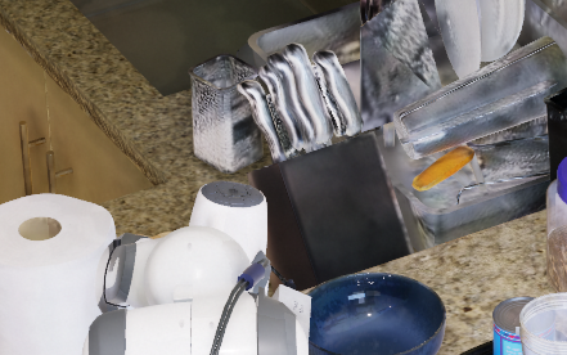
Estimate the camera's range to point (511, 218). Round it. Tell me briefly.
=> Looks like 488 cm.
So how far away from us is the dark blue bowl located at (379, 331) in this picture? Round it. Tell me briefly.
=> Maybe 453 cm.
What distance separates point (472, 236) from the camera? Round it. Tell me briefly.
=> 471 cm, roughly.
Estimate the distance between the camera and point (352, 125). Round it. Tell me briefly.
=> About 475 cm.
